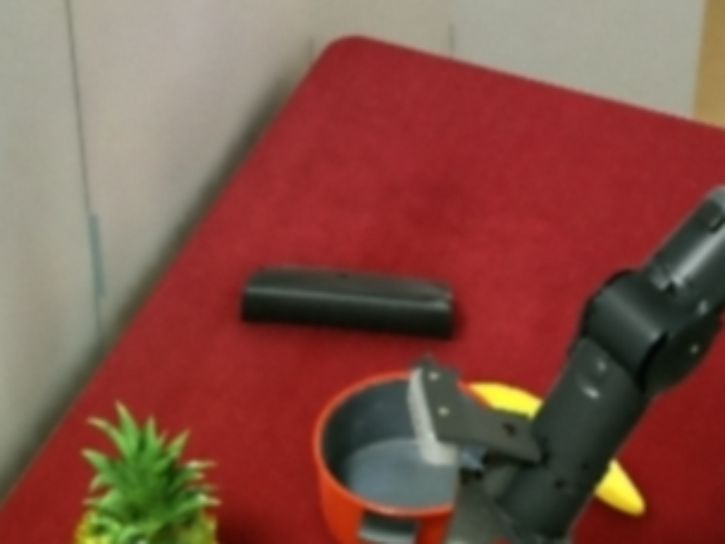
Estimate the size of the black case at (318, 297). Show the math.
Real size: about 17.1 cm
Opposite edges: (243, 290), (452, 310)
Size in the image = sqrt((452 - 243)^2 + (310 - 290)^2) = 210 px
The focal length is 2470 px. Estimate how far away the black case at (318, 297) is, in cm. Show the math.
Depth = focal length * real size / size in the image = 2470 * 17.1 / 210 = 201.1 cm
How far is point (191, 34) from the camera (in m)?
2.08
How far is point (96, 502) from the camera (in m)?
1.69
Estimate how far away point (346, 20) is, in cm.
244.9
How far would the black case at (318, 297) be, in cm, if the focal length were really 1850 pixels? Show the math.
Depth = focal length * real size / size in the image = 1850 * 17.1 / 210 = 150.6 cm
